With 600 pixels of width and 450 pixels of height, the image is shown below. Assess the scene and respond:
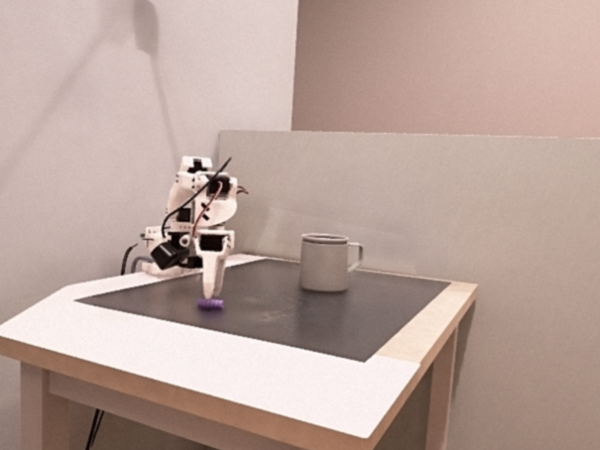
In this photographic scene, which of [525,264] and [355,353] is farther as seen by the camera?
[525,264]

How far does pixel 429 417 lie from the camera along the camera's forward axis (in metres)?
1.070

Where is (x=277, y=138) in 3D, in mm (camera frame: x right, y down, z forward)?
(-58, -217, 1263)

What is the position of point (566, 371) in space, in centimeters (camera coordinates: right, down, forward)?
(54.7, 30.0, 101.5)

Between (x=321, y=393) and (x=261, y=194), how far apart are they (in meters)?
0.878

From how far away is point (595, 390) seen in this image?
0.995 metres

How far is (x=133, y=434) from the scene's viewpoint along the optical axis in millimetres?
1125

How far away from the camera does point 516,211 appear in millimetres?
1043

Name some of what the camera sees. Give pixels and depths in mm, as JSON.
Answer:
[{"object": "light grey cup", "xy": [319, 266], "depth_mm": 883}]

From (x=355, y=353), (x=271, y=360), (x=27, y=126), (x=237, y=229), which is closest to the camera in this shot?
(x=271, y=360)

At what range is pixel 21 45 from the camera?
2.692 ft

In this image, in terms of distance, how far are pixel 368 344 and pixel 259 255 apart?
2.379ft

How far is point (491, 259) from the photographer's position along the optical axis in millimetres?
1066

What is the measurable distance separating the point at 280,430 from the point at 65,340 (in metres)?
0.289

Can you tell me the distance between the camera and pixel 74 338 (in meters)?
0.561

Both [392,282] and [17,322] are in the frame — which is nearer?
[17,322]

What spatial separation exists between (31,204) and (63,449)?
433 millimetres

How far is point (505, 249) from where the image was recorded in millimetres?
1054
